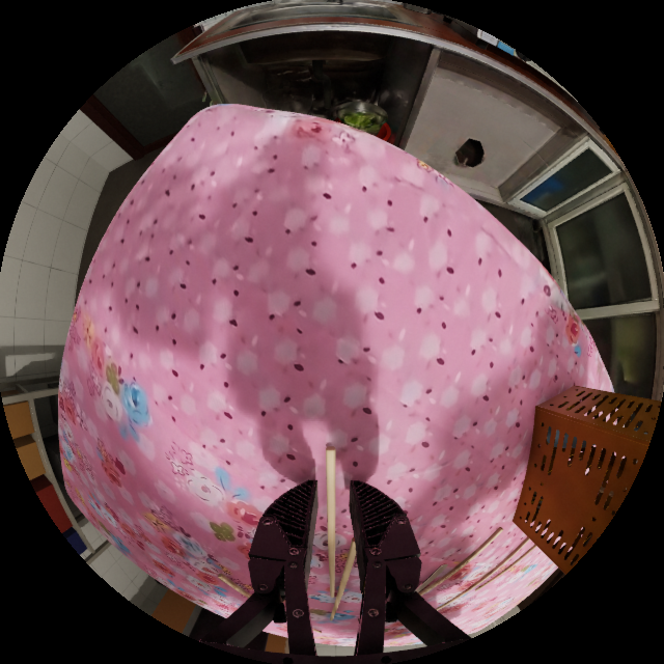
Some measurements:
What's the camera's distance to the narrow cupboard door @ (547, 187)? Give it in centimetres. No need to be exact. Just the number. 57
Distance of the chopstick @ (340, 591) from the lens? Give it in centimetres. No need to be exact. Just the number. 14
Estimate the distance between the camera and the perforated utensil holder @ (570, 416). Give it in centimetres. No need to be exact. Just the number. 10
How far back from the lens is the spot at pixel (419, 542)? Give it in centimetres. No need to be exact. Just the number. 14
